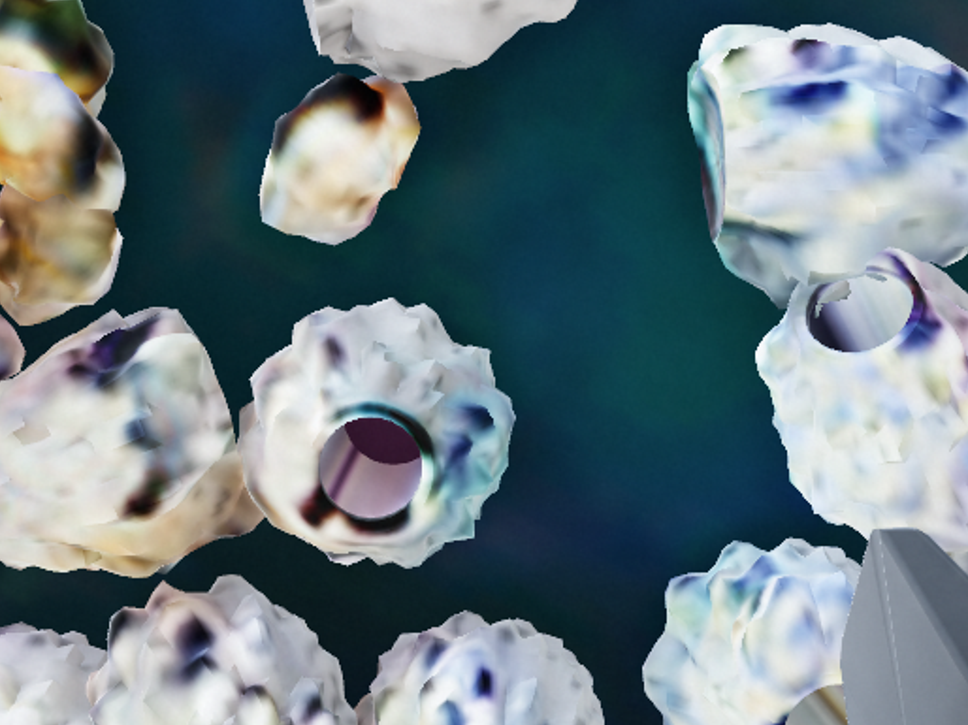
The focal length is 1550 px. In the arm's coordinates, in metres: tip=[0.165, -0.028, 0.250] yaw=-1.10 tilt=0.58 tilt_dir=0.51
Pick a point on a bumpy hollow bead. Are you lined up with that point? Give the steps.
Bumpy hollow bead: pixel (935, 462)
Going straight down, the gripper lands at: (424, 293)
Gap right in the image ~ 0.071 m
Gap up in the image ~ -0.017 m
Image right, in the arm's axes = (cos(yaw), sin(yaw)) = (cos(-1.10), sin(-1.10)) = (0.454, -0.891)
Image up, in the arm's axes = (-sin(yaw), cos(yaw)) = (0.891, 0.454)
Move = gap right * image right + gap up * image up = 0.071 * (0.454, -0.891) + (-0.017) * (0.891, 0.454) = (0.017, -0.071) m
Goal = tip + move = (0.165, -0.028) + (0.017, -0.071) = (0.182, -0.099) m
Distance to move = sqrt(0.017**2 + (-0.071)**2) = 0.073 m
Lined up (within 0.02 m)? 0.073 >= 0.02, so no
